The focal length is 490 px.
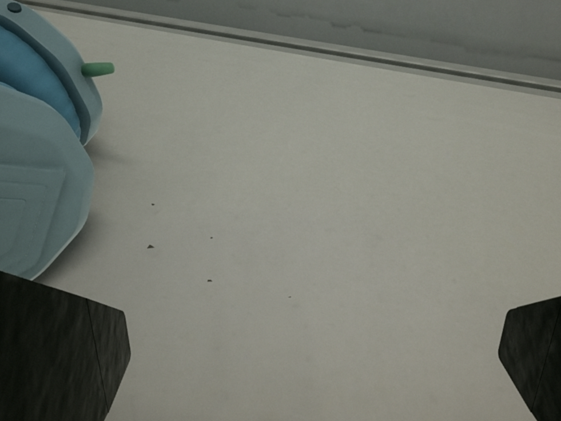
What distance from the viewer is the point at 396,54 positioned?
1.317ft

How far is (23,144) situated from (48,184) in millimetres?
18

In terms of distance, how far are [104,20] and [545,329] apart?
439 millimetres

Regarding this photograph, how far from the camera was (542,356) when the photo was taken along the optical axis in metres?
0.083

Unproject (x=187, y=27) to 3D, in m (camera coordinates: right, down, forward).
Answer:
(-0.082, -0.161, 0.426)

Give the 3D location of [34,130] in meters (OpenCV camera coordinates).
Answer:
(-0.091, -0.030, 0.180)

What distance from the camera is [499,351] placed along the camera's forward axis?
0.099 meters

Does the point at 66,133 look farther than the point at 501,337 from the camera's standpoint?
Yes

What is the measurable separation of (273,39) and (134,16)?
0.426ft

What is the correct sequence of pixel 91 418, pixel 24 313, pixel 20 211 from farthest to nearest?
pixel 20 211
pixel 91 418
pixel 24 313

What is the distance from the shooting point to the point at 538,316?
0.276 feet

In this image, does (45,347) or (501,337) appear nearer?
(45,347)

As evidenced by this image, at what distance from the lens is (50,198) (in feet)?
0.632

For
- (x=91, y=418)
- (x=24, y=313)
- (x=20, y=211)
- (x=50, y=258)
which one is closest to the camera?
(x=24, y=313)

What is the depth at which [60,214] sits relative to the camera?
20.2cm

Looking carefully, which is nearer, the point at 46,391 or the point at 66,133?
the point at 46,391

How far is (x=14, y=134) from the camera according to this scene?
175 millimetres

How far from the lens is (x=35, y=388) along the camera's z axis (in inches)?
2.51

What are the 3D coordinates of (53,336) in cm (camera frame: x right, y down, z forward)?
(-3.2, 1.7, 6.8)

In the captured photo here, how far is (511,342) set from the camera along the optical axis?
0.309 feet

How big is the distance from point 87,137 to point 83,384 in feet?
0.671
